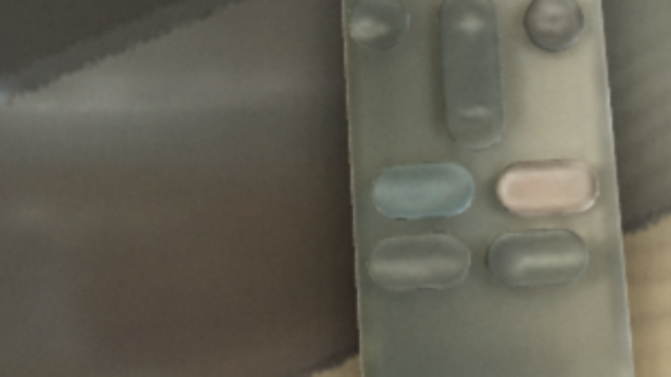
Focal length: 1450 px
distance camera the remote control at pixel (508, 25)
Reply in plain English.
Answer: The camera is 0.191 meters from the remote control at pixel (508, 25).
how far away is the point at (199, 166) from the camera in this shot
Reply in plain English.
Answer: Its depth is about 0.210 meters.
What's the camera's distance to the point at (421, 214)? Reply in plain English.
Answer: I'd say 0.185 meters.
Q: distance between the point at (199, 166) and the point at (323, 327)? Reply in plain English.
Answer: 0.029 meters or so.
